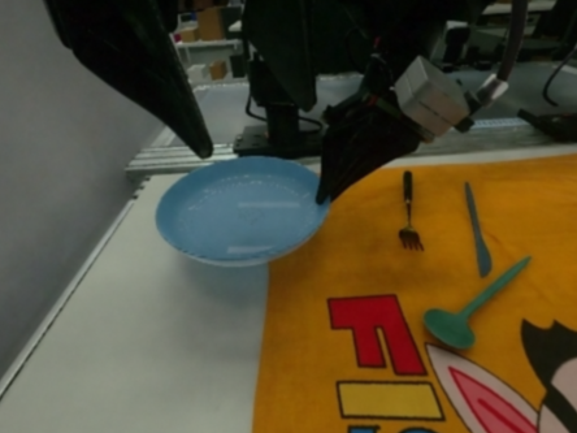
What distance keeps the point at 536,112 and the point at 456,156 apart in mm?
259

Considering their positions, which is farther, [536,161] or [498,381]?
[536,161]

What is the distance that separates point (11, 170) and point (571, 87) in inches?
46.89

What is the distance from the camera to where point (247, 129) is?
1.985 ft

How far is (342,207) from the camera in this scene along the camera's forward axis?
392 mm

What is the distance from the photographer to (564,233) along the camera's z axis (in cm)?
32.7

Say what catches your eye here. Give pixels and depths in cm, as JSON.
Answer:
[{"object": "blue knife", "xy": [481, 252], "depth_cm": 30.6}, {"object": "fork", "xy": [412, 233], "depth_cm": 33.9}, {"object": "blue plate", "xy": [221, 226], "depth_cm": 31.8}, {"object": "teal spoon", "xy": [441, 321], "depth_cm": 24.4}]

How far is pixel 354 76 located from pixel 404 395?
0.991m

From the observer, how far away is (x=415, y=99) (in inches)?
7.06

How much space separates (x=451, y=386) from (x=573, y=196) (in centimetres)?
36.5

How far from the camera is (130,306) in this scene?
287mm

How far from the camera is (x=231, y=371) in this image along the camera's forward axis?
0.228 meters

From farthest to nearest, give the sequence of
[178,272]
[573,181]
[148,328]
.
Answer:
[573,181] > [178,272] > [148,328]

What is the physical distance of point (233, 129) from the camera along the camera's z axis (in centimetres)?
65.3

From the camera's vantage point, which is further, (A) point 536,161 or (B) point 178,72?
(A) point 536,161

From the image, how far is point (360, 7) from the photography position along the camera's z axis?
0.781ft

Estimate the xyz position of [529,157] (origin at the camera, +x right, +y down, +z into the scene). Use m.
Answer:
(0.426, -0.101, 0.476)

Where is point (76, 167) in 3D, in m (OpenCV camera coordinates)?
(-0.325, -0.074, 0.421)
